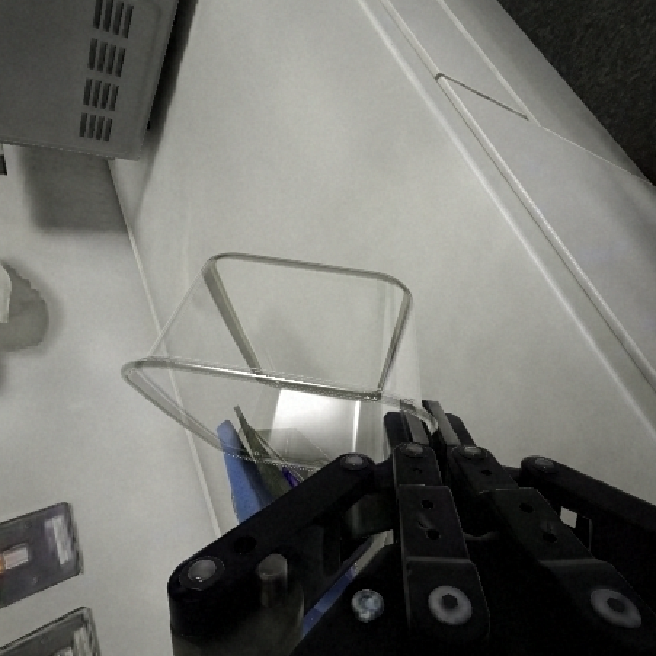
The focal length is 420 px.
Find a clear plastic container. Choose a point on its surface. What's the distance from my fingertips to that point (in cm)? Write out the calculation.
Where the fingertips would meet: pixel (416, 422), depth ≈ 16.7 cm
Clear plastic container: pixel (351, 342), depth ≈ 13.3 cm
Forward = object depth − fingertip depth = 13.3 − 16.7 = -3.4 cm
Right of the fingertips ≈ -2.6 cm
Down from the fingertips ≈ -3.4 cm
Straight-line distance = √(forward² + right² + down²) = √((-3.4)² + (-2.6)² + (-3.4)²) = 5.5 cm
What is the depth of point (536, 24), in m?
1.063
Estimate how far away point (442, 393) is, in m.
0.285
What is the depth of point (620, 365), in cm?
21.6
